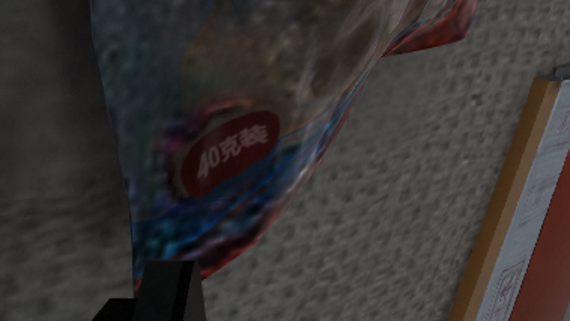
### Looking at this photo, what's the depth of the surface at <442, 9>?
Roughly 9.6 inches.

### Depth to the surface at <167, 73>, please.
Roughly 7.3 inches.

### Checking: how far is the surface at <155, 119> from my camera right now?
Roughly 7.5 inches.

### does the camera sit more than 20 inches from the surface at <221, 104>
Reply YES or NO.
NO.

